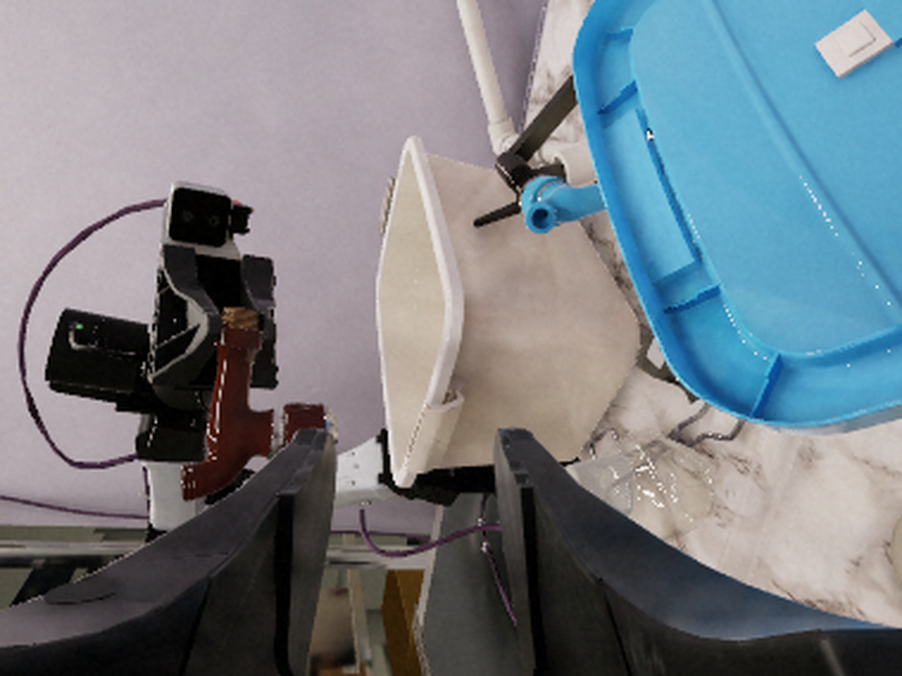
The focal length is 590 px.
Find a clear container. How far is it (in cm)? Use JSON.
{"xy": [665, 512], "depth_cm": 37.4}
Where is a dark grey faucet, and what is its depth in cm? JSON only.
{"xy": [515, 177], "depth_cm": 54.2}
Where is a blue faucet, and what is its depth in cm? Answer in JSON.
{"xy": [555, 201], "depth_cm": 39.9}
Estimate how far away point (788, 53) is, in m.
0.213
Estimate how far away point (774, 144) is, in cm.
20.5
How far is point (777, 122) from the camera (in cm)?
20.6
